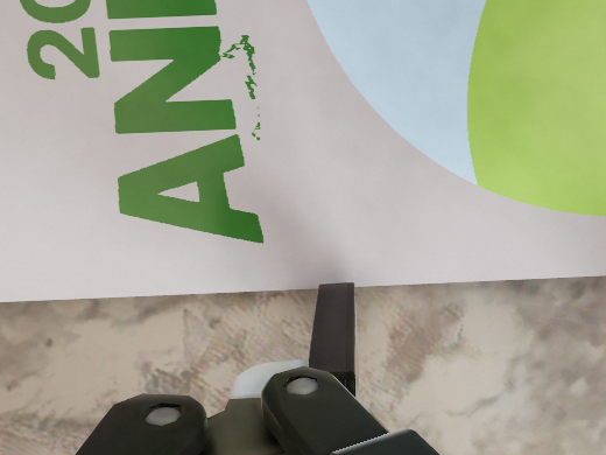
How far off is pixel column 287, row 257 from whoever took this picture? In millimeters, please.
It's 167 mm away.
what is distance of pixel column 213, row 424 to the camera
In millimeters, please.
I'd say 123 mm.
Where along the depth axis is pixel column 67, row 291, counting from the camera? In millimeters, please.
About 171 mm.
Pixel column 358, row 216 — depth? In millimeters, please.
I'd say 163 mm.
I'd like the distance from the camera to pixel column 222, row 394. In millimeters, please.
Estimated at 184 mm.
How far into the scene is pixel column 103, row 373, counting from the camera? In millimeters, please.
Its depth is about 183 mm.
